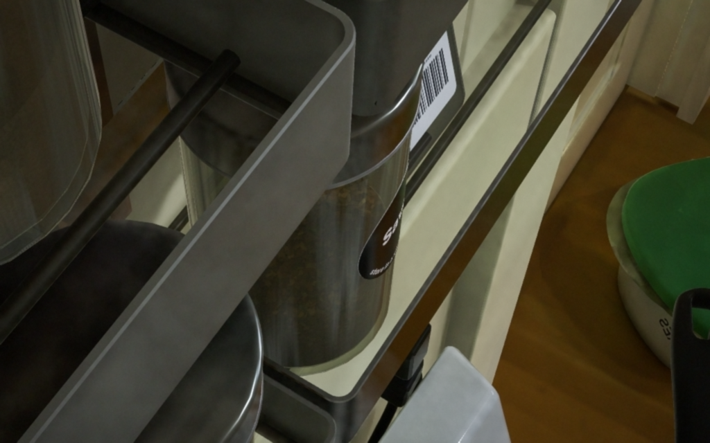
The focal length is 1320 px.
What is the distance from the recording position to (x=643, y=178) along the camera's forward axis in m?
1.798

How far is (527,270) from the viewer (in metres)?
1.925

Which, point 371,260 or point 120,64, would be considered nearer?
point 371,260

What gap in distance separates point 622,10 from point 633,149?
1749 mm

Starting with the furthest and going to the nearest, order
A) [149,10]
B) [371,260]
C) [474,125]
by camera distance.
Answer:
[474,125] → [371,260] → [149,10]

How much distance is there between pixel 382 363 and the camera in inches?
10.98

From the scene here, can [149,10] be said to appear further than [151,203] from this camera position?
No

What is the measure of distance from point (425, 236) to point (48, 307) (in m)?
0.417

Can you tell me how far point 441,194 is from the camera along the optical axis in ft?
1.932

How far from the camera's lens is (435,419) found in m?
0.702

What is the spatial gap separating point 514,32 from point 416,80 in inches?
16.14

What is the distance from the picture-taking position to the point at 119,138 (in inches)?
12.29

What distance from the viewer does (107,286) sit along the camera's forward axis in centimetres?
19.5

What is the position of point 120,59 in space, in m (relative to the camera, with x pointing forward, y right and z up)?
(0.299, -0.053, 0.037)

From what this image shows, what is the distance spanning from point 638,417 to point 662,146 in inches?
18.29

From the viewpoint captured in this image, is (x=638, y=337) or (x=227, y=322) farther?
(x=638, y=337)

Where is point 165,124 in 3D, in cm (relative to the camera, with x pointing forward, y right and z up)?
(17.0, -2.4, 1.3)

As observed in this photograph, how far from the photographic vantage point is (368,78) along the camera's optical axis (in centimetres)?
17.6

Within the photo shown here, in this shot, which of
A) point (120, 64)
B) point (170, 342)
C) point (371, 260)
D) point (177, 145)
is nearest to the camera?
point (170, 342)

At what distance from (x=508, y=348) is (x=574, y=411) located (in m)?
0.127

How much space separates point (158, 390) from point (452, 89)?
0.550 ft

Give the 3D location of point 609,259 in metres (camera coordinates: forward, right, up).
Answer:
(1.942, 0.374, -0.056)

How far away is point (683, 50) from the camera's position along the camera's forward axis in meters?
1.993
